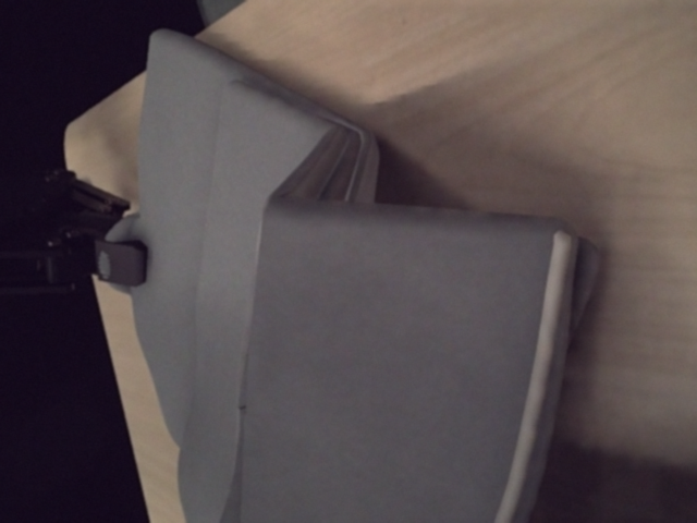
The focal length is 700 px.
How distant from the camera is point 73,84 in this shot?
1304mm

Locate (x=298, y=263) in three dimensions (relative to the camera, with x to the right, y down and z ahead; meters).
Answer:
(-0.009, 0.000, 0.126)

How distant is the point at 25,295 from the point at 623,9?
3.877 feet

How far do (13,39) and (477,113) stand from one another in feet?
4.39

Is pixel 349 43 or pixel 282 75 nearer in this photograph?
pixel 349 43

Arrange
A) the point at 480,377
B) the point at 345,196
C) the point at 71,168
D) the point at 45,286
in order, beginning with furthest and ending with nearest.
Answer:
the point at 71,168 > the point at 45,286 > the point at 345,196 > the point at 480,377

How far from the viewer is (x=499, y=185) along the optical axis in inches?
6.13

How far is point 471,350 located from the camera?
124 mm

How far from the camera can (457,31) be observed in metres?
0.16

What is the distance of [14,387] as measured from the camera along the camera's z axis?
1.13 m

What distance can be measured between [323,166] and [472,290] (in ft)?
0.15

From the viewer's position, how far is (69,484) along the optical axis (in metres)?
1.16

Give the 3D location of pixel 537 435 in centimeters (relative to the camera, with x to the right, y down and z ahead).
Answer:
(3.3, 3.0, 12.2)

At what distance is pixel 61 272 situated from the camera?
0.884 feet

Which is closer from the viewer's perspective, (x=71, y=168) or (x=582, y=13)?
(x=582, y=13)

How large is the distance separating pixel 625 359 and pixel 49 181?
0.868ft

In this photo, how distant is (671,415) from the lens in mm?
134

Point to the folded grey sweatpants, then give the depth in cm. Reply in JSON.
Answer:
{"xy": [297, 332], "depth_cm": 13.0}
